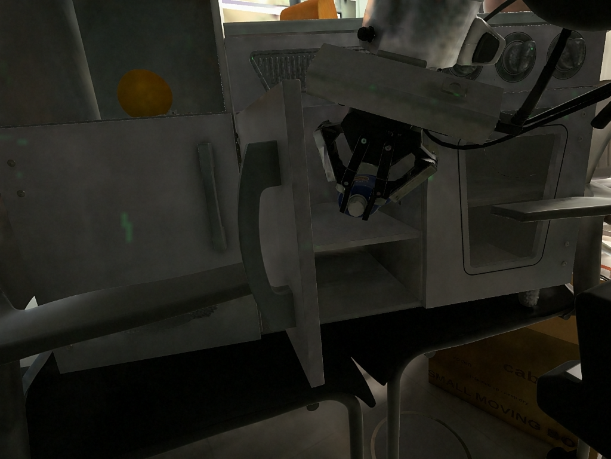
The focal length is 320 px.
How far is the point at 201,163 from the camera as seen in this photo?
35.6 cm

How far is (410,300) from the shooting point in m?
0.498

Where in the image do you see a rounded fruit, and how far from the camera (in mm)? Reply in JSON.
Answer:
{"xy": [135, 92], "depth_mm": 395}

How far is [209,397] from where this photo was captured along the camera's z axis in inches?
16.24

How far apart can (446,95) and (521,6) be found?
43.1 cm

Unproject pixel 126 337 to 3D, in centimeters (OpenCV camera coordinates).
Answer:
(-22.8, 13.8, 41.3)

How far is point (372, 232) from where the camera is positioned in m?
0.480

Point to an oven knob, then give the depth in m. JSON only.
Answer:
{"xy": [521, 63], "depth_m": 0.403}

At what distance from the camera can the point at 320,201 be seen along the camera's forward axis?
71.7cm

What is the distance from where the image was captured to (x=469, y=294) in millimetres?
494

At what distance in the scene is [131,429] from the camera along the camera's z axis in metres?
0.387

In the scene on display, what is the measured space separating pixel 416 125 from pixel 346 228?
29.1cm

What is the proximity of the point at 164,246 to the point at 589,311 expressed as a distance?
1.289 feet

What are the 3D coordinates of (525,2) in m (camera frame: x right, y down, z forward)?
(0.115, -0.118, 0.169)

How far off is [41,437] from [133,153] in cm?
34.2

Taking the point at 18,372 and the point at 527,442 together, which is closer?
the point at 18,372

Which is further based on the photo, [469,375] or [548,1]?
[469,375]

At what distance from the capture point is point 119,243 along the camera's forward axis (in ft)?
1.256

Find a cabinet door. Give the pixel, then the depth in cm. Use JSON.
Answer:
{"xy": [274, 192], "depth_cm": 22.2}

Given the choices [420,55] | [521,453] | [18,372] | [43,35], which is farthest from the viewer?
[521,453]
